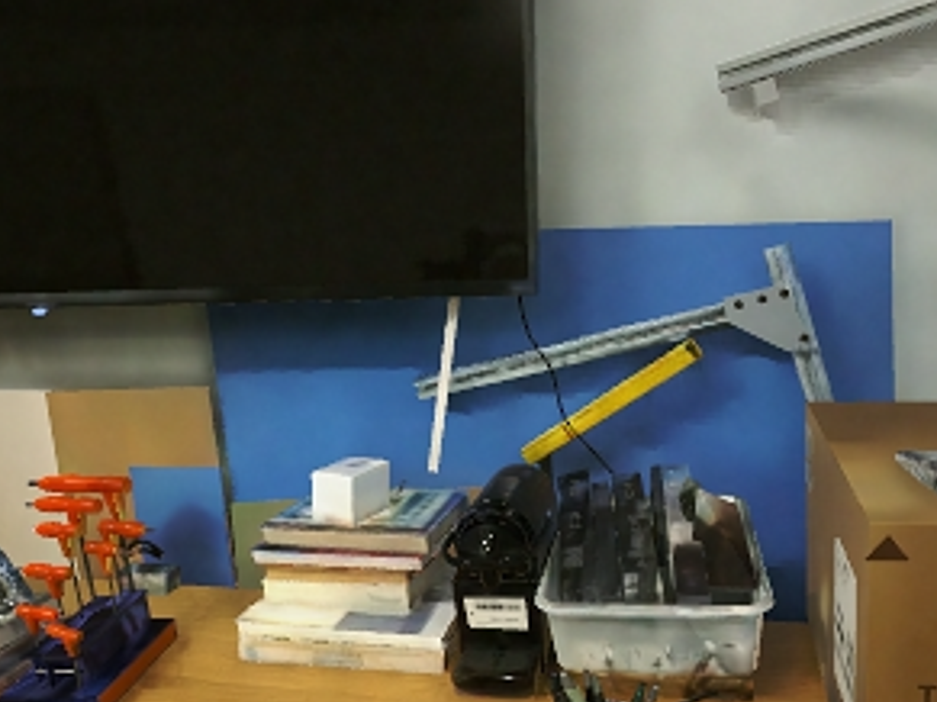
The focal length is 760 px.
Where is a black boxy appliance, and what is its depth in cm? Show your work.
Pixel: (503, 664)
Endpoints: (499, 470), (499, 697)
Apparent size = 697 - 470 = 227 px
Physical size ≈ 27.8 cm
Distance from the camera = focal length × physical size / apparent size = 760 × 27.8 / 227 = 93.1 cm
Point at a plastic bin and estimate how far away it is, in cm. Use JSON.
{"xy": [603, 645], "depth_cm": 85.5}
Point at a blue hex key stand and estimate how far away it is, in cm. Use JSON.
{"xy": [140, 642], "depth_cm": 100.0}
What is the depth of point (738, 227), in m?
1.232
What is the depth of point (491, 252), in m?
1.130
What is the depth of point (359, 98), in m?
1.109
